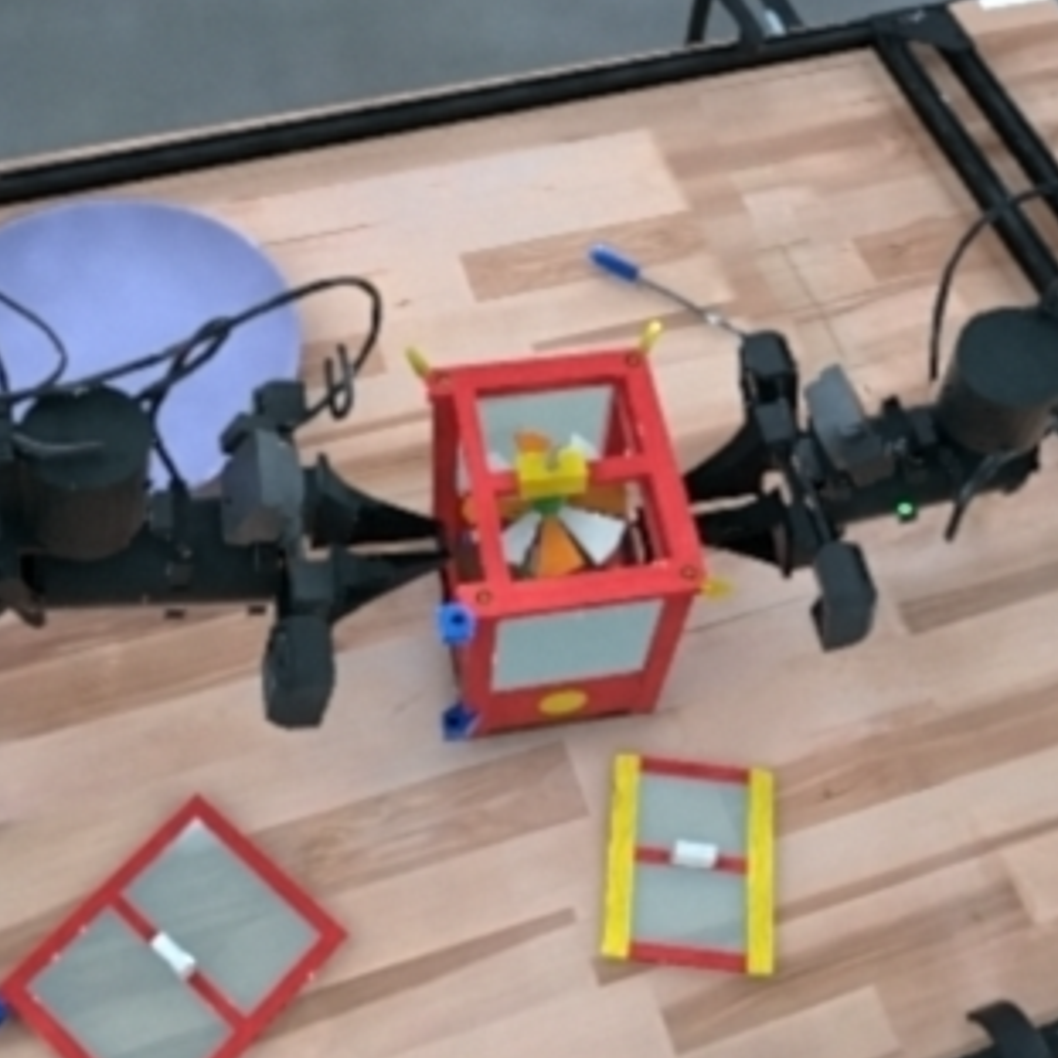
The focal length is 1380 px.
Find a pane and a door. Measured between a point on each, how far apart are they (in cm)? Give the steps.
Pane: pixel (661, 896), depth ~ 74.8 cm
Door: pixel (144, 998), depth ~ 69.9 cm
Difference across the image ~ 26.7 cm
Depth difference = 74.8 - 69.9 = 4.9 cm
Distance = sqrt(difference across the image**2 + depth difference**2) = sqrt(26.7**2 + 4.9**2) = 27.1 cm
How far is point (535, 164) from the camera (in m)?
1.05
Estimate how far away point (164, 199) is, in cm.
100.6
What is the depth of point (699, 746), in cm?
80.3
